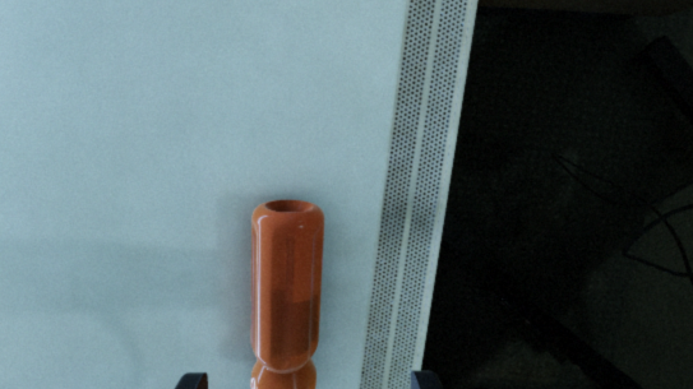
Find: distance between gripper tips and the orange screwdriver. In mm, please. Leave out the unit.
=> 34
Find: distance between gripper tips and pixel x=84, y=115. In mm, please. Leave out the unit.
=> 146
Find: distance between gripper tips and pixel x=213, y=52. In mm, please. Leave out the unit.
=> 134
